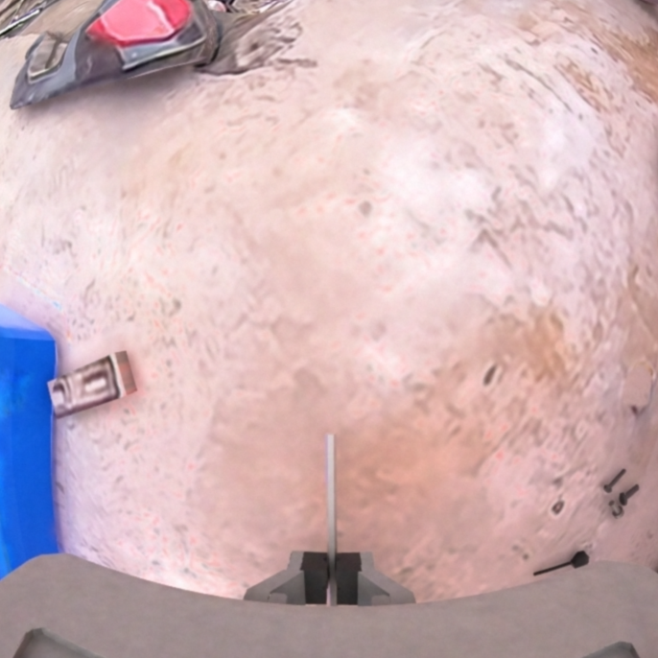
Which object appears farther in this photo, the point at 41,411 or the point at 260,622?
the point at 41,411

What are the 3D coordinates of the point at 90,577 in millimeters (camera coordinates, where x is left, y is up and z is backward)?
(74, -77, -72)

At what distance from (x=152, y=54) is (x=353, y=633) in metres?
0.34

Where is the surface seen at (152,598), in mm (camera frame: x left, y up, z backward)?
(51, -77, -72)

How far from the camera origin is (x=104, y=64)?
0.637 ft

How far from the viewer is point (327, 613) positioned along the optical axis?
7.5 cm

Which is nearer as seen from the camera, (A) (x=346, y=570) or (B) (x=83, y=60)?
(A) (x=346, y=570)

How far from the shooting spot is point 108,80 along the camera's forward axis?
0.20 meters

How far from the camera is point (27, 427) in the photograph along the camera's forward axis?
0.546ft

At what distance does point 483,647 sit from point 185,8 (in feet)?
1.34

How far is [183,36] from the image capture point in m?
0.20

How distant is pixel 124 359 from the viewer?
0.18 metres

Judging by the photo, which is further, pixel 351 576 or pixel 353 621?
pixel 351 576

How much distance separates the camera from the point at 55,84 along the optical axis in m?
0.20

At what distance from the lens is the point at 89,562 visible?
0.265 feet

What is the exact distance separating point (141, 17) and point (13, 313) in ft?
0.86

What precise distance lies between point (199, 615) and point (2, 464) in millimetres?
186
